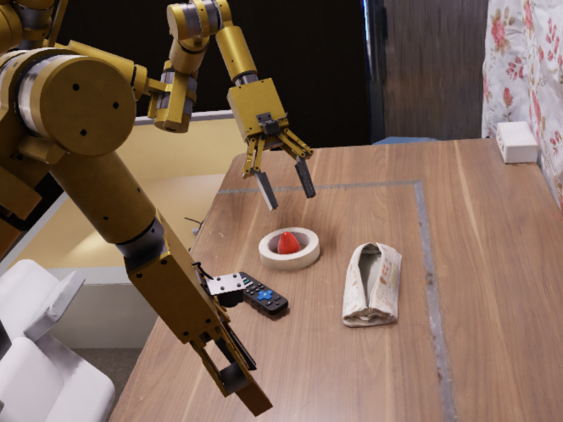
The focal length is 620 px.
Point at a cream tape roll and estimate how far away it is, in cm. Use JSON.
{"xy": [269, 262], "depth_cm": 115.1}
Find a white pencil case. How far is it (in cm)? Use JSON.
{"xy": [367, 302], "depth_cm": 104.0}
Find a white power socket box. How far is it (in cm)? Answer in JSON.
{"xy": [522, 138], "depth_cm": 142.5}
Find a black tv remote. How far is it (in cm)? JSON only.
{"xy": [259, 292], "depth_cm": 106.2}
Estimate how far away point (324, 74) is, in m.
2.719
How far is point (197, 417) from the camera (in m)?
0.865
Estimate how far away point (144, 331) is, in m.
2.305
